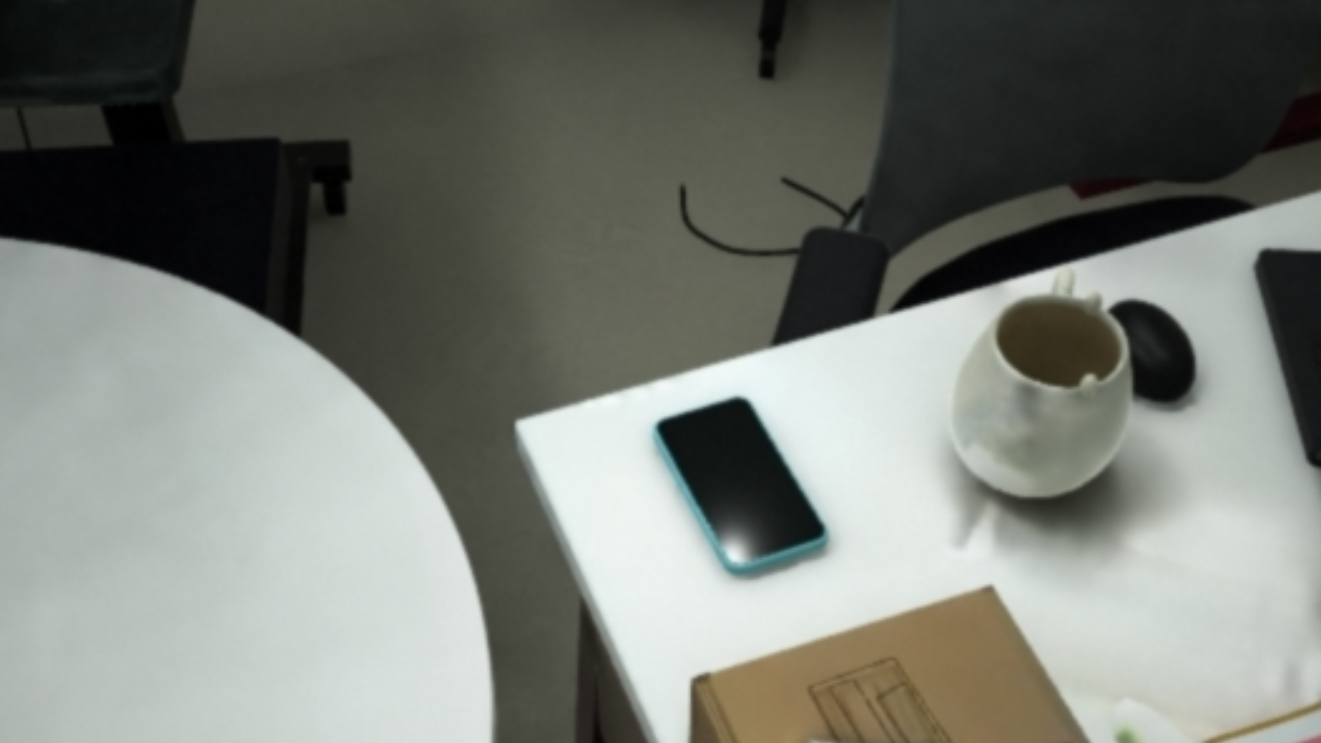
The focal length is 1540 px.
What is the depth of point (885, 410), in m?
1.050
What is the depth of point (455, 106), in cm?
247.0
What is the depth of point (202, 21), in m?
2.601
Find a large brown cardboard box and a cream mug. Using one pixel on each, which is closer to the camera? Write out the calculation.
Large brown cardboard box: pixel (940, 678), depth ≈ 81.8 cm
Cream mug: pixel (1051, 380), depth ≈ 103.7 cm
Compare the depths: 81.8 < 103.7
Closer: large brown cardboard box
